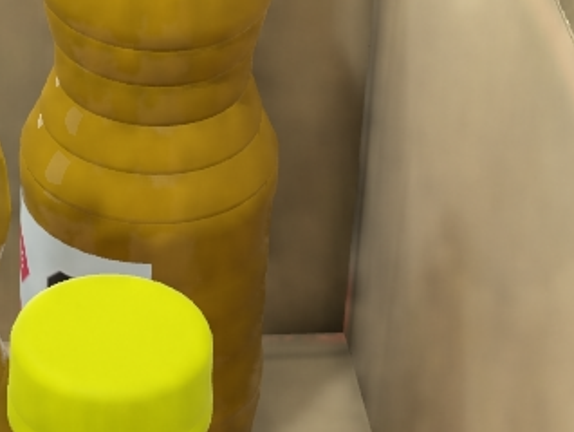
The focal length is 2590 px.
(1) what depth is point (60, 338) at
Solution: 0.395 m.
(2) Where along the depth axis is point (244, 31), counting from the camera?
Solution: 0.588 m.
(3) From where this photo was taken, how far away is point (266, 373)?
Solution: 0.700 m.
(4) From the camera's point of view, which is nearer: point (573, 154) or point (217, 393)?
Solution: Point (573, 154).
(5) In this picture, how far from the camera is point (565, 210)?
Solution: 0.498 m.
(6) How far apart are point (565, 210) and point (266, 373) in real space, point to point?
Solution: 0.215 m.
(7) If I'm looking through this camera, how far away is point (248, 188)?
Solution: 0.609 m.
